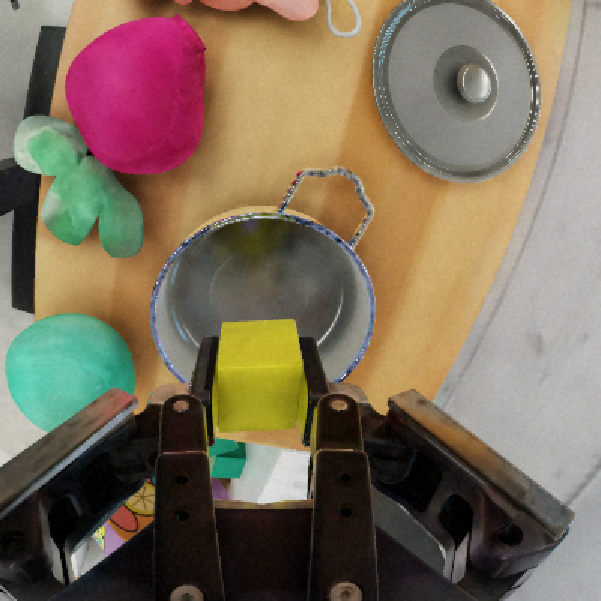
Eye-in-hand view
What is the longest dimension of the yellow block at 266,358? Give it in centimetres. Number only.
4.0
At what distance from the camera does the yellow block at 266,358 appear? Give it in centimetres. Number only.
12.5
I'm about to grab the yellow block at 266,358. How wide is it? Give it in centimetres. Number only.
2.7
